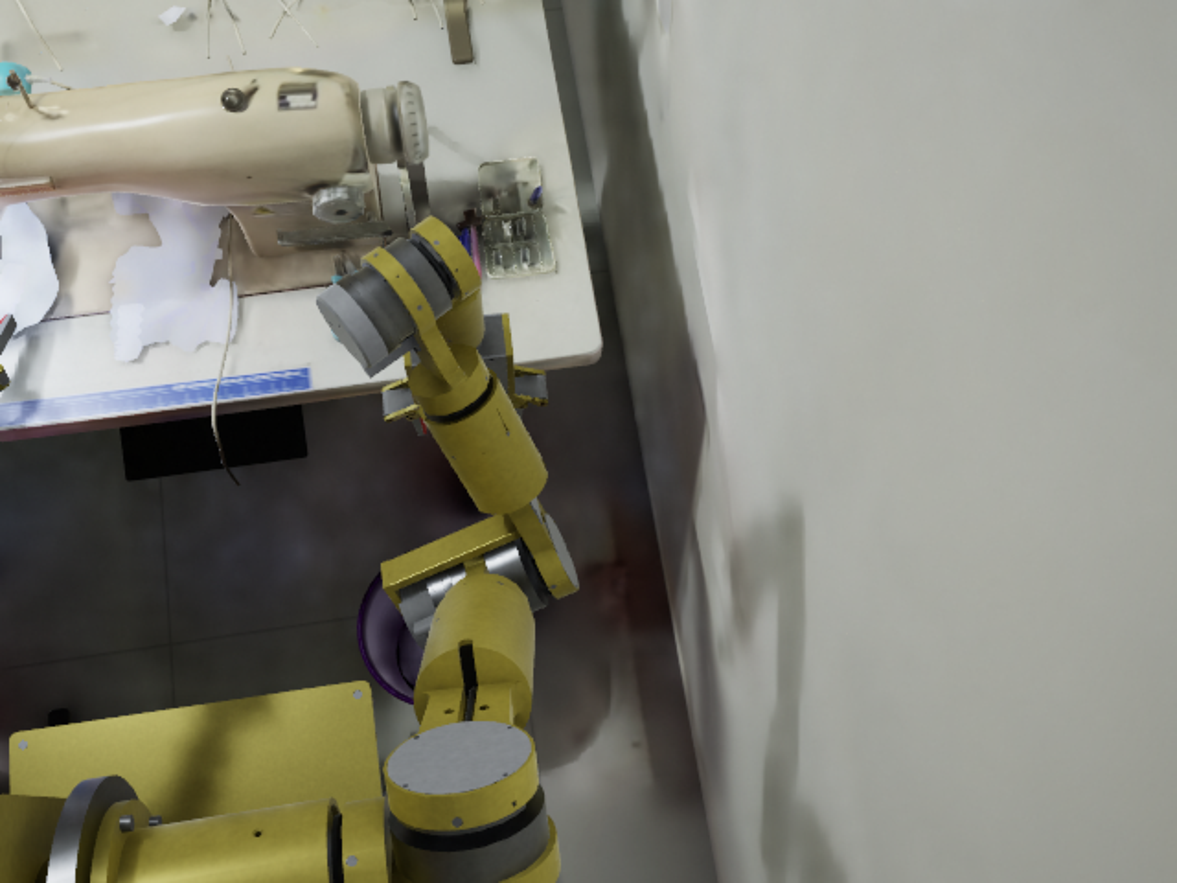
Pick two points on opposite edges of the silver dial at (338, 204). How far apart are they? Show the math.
True size ≈ 5.2 cm
Opposite edges: (312, 207), (363, 202)
Apparent size = √((363 - 312)² + (207 - 202)²) = 51 px
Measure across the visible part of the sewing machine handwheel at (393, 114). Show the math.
True size ≈ 6.6 cm
Opposite edges: (390, 90), (399, 157)
Apparent size = √((399 - 390)² + (157 - 90)²) = 68 px
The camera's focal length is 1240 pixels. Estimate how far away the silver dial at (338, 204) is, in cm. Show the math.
Depth = focal length × true size / apparent size = 1240 × 5.2 / 51 = 126.4 cm
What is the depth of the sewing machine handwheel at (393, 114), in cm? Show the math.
Depth = focal length × true size / apparent size = 1240 × 6.6 / 68 = 120.4 cm
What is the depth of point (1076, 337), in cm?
60.5
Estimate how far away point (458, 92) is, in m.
1.48
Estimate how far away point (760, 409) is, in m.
1.27
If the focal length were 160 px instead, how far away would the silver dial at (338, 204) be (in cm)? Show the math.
Depth = focal length × true size / apparent size = 160 × 5.2 / 51 = 16.3 cm
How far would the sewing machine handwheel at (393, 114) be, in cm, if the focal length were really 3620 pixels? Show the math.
Depth = focal length × true size / apparent size = 3620 × 6.6 / 68 = 351.4 cm
